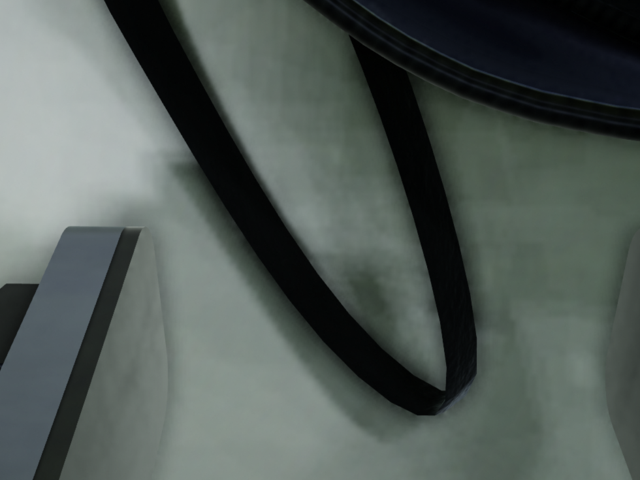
How far apart, point to point, are the surface at (317, 433) and the surface at (264, 183)? [inches]
Somewhere around 1.2 inches.

The surface at (409, 261) — depth? [inches]
Roughly 4.3 inches from the viewpoint.

From this vantage point, how far off is the surface at (264, 183)? [inches]
Around 4.2 inches.

How far is the surface at (78, 198) from me, looking through this camera? [inches]
4.2 inches or so.

Next, the distance between the surface at (409, 261) and the surface at (78, 198). [inches]
Roughly 1.5 inches.

